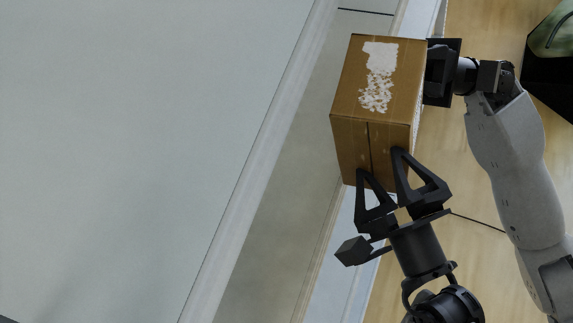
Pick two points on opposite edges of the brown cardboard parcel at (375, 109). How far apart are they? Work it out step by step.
True span ~ 18.3 cm
Endpoints: (369, 171), (383, 35)
Apparent span = sqrt((383 - 369)**2 + (171 - 35)**2) = 137 px
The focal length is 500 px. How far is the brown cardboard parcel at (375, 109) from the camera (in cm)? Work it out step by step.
Distance = focal length * true span / apparent span = 500 * 18.3 / 137 = 66.8 cm
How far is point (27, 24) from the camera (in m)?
0.587
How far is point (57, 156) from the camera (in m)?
0.488
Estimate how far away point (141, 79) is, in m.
0.513
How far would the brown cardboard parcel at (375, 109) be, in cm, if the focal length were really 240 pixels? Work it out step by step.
Distance = focal length * true span / apparent span = 240 * 18.3 / 137 = 32.1 cm
